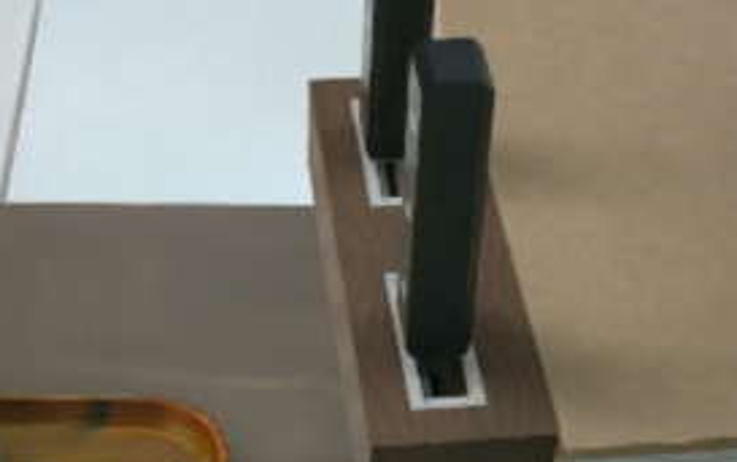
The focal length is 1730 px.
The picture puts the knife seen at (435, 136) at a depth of 14.7 inches.
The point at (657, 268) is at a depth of 17.6 inches.
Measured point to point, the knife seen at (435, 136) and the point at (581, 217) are 3.9 inches apart.
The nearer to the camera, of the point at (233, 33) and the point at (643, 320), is the point at (643, 320).
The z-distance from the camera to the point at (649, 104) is 19.7 inches.
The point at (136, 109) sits 35.1 inches from the camera.
